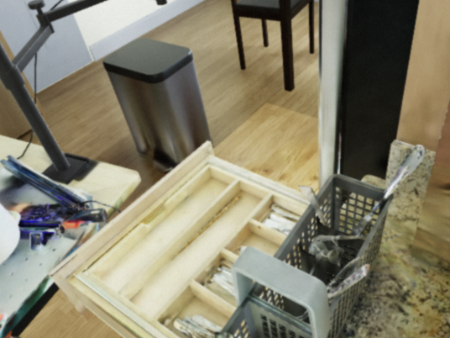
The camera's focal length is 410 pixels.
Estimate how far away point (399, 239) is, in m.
0.703
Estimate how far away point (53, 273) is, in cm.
80.2
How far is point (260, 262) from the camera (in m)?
0.424
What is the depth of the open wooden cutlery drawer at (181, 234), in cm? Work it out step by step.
Real size ≈ 45.7 cm
Edges: (115, 331), (231, 163)
Size in the image = √((231 - 115)² + (331 - 163)²) = 204 px
Depth = focal length × real size / size in the image = 410 × 45.7 / 204 = 91.8 cm
